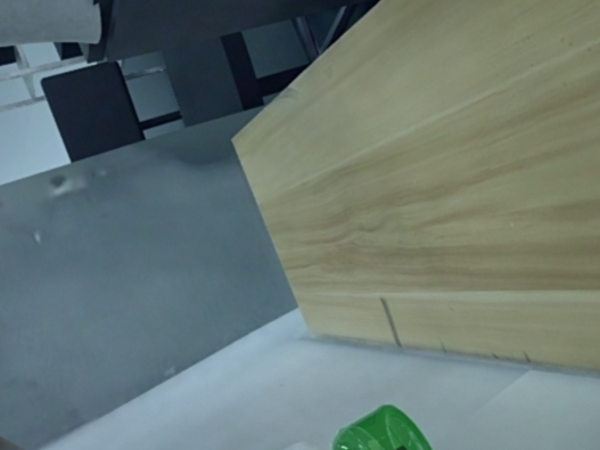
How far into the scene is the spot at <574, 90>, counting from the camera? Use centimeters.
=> The depth is 30.6 centimeters.
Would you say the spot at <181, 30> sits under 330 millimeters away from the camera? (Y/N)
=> N
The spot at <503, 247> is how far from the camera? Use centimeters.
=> Roughly 39.8 centimeters.
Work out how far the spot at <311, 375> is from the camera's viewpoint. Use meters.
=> Roughly 0.634 meters from the viewpoint.
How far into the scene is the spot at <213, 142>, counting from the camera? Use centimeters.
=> The spot at <213, 142> sits about 107.0 centimeters away.
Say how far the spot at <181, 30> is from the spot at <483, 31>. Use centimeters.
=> I get 31.9 centimeters.
